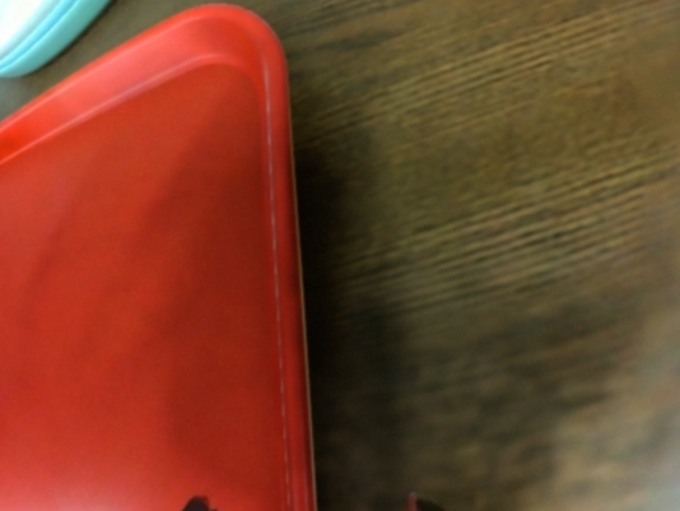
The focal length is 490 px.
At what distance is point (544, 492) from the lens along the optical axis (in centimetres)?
10.4

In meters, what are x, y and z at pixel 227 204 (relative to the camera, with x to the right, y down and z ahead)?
(-0.037, -0.017, 0.156)

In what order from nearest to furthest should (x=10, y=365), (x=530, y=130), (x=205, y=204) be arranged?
(x=530, y=130) → (x=205, y=204) → (x=10, y=365)

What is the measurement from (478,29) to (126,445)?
0.594ft

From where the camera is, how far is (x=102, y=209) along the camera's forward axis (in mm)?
181

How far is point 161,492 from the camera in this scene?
14.0 centimetres

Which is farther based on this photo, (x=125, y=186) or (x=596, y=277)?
(x=125, y=186)

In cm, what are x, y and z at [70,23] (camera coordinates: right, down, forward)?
(-14.2, -12.3, 21.1)

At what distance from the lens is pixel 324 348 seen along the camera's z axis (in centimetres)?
13.5

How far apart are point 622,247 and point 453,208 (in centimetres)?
4.7

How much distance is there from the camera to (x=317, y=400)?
132 mm

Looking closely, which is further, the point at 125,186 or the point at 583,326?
the point at 125,186

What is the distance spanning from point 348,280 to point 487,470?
6.4 cm

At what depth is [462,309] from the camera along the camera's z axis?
0.123 metres

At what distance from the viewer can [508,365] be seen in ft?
0.378

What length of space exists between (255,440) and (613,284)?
4.14 inches

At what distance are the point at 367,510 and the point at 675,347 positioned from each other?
8.9cm

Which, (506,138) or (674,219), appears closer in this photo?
(674,219)

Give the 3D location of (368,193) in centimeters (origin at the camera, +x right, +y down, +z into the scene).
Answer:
(0.8, -1.8, 14.1)

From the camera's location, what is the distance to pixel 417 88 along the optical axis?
0.467 ft

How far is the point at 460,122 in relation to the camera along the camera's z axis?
13.4 centimetres

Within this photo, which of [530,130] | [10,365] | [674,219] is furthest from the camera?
[10,365]

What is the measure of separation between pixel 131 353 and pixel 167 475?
0.045m
